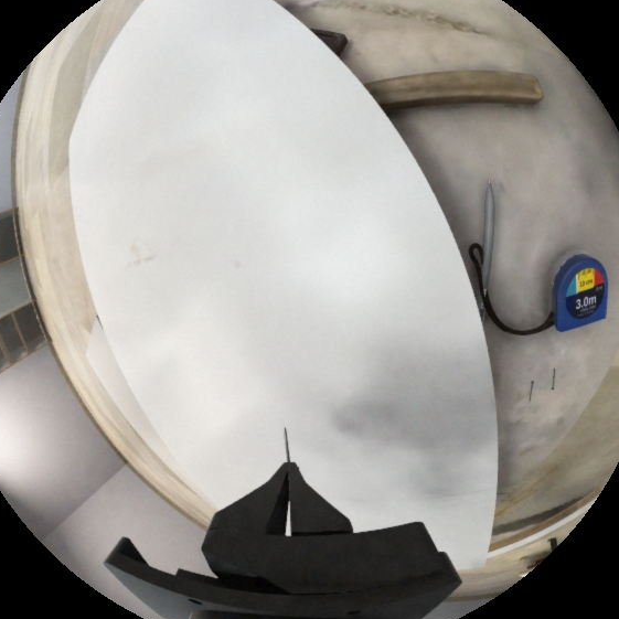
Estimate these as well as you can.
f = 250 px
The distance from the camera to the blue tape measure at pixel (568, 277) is 11.1 centimetres.
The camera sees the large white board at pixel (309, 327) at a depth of 14.5 centimetres.
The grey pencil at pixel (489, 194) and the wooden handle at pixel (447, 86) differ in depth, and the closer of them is the wooden handle.
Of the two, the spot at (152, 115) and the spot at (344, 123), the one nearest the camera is the spot at (344, 123).
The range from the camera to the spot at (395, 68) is 12.2 centimetres.
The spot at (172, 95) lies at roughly 13.3 centimetres from the camera.
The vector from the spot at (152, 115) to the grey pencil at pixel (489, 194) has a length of 30.4 centimetres.
